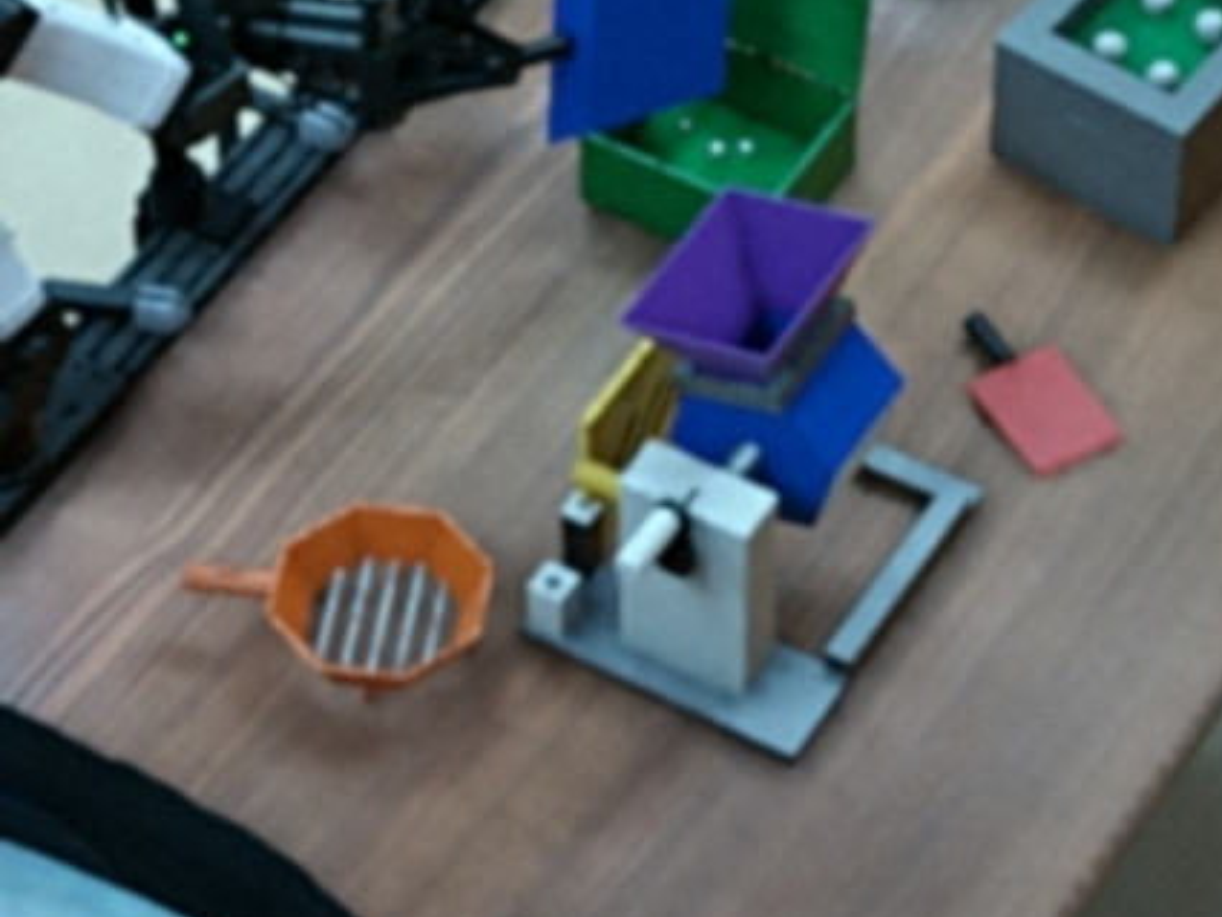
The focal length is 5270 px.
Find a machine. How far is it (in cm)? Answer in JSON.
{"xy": [789, 447], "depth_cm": 333.9}
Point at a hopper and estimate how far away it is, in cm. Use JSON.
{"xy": [705, 286], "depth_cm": 336.4}
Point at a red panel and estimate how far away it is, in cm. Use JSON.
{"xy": [1042, 392], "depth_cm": 358.8}
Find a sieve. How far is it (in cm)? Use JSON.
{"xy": [343, 544], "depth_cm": 344.1}
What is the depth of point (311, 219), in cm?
369.0
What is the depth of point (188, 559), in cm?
347.2
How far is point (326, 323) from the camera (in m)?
3.622
